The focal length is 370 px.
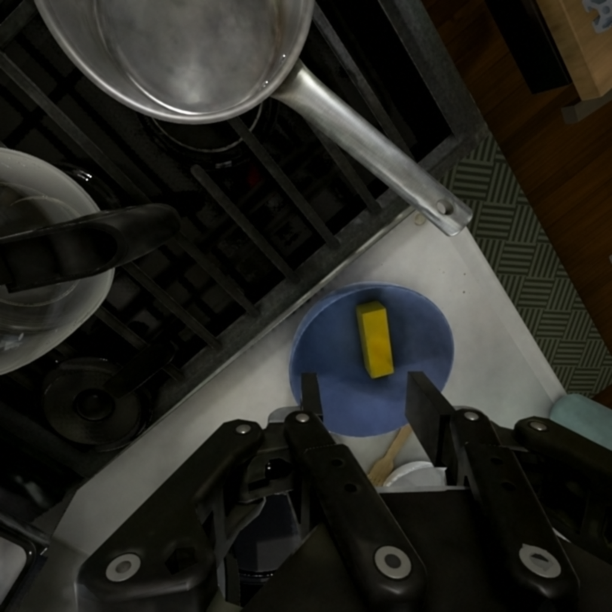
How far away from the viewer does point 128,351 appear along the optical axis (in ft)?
1.31

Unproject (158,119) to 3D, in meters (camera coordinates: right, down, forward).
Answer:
(-0.130, -0.164, 0.325)

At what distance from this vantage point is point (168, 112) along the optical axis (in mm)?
225

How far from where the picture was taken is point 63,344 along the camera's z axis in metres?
0.34

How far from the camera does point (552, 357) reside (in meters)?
1.65

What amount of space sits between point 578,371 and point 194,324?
194.1 cm

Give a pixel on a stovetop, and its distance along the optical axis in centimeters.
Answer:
(274,306), 36.4 centimeters

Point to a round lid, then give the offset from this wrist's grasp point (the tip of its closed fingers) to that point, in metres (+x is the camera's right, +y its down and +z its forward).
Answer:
(82, 403), offset (-0.239, 0.055, 0.186)

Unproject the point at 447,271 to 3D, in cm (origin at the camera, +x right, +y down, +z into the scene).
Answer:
(16.1, -3.9, 42.0)

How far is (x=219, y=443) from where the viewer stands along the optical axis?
104 mm

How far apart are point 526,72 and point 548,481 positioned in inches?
21.04

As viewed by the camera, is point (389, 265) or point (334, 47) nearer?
point (334, 47)

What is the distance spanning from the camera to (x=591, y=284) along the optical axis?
1561mm

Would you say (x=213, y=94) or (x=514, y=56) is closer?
(x=213, y=94)

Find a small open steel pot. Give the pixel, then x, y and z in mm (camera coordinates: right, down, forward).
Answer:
(195,45), at (-83, -195, 276)

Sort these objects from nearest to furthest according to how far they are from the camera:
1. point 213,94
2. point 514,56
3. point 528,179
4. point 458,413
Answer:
point 458,413, point 213,94, point 514,56, point 528,179

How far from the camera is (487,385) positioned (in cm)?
48.5

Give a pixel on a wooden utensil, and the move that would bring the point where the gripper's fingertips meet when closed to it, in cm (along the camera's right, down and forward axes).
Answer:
(382,475), offset (7.9, 19.2, 33.6)

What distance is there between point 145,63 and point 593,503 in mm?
352

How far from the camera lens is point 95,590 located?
62 millimetres
